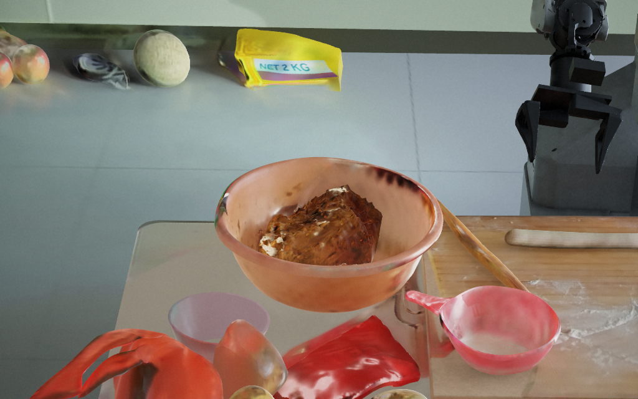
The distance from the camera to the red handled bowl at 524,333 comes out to 6.4 ft.
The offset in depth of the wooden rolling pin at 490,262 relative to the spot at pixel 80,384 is 1.6 ft.
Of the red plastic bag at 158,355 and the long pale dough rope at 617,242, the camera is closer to the red plastic bag.
